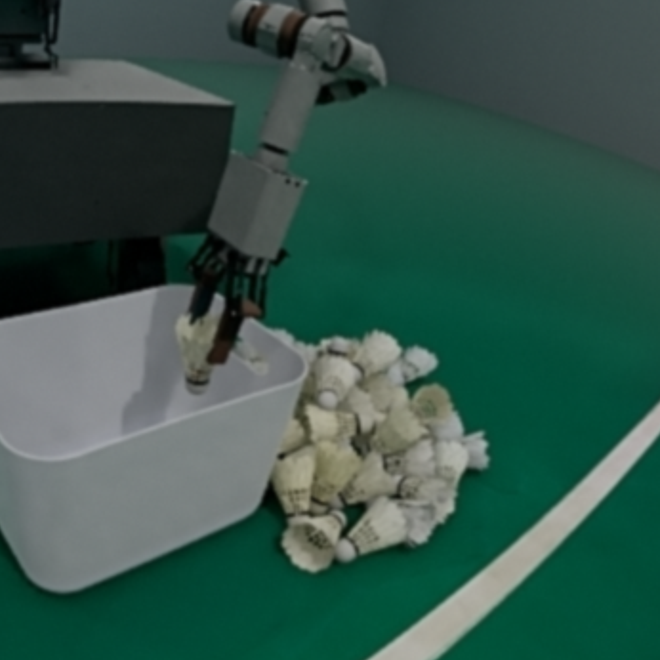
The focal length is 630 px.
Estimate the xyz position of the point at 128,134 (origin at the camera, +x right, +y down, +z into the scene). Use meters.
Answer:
(-0.257, -0.255, 0.763)

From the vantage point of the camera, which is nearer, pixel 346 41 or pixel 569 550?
pixel 346 41

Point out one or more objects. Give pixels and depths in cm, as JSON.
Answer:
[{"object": "white plastic bin", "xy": [75, 491], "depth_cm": 47.6}, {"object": "cream shuttlecock", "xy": [332, 460], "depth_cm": 70.2}]

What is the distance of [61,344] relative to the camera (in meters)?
0.66

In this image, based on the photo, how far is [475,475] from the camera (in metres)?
0.86

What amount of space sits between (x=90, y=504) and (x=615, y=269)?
1.89 m

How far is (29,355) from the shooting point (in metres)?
0.64

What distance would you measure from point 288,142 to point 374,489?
1.330 feet

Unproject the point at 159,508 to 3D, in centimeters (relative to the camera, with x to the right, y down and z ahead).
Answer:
(-16.0, 17.0, 56.9)

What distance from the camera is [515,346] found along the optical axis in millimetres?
1271

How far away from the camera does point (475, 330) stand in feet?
4.26

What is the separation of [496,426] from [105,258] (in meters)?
0.84

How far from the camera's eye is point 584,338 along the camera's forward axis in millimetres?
1385

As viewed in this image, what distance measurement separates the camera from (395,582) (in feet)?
2.18

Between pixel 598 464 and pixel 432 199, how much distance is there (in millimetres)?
1463

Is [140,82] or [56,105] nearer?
[56,105]

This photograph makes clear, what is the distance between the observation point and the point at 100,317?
0.69 m

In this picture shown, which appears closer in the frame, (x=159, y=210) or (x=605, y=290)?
(x=159, y=210)
